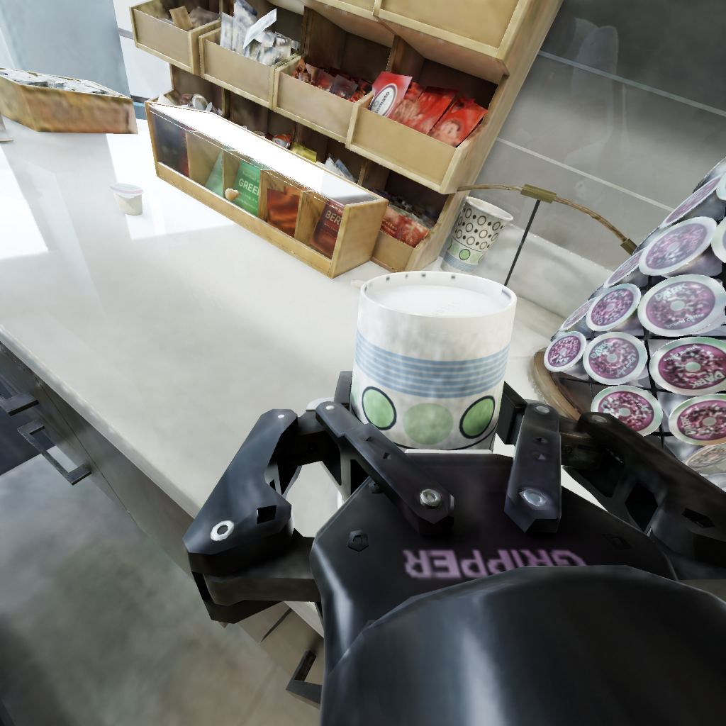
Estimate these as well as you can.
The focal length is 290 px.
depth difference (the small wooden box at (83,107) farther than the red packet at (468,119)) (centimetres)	14
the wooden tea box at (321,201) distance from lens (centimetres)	35
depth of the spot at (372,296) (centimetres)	13
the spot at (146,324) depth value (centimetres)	25
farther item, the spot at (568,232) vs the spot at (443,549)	spot at (568,232)
